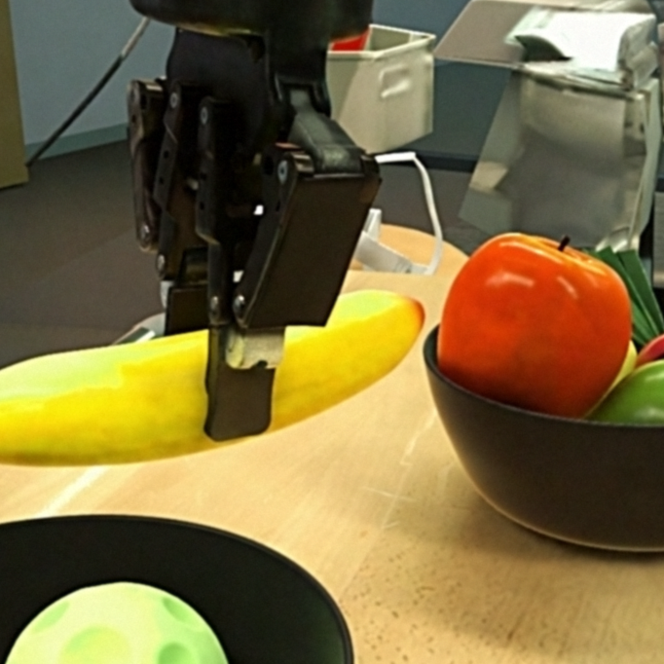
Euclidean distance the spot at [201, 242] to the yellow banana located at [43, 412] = 3 inches
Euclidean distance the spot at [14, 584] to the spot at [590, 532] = 8 inches
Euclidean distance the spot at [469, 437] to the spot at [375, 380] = 3 inches
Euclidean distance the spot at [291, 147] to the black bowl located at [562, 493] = 8 inches
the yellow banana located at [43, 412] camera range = 15 inches
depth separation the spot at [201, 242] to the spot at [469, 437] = 3 inches
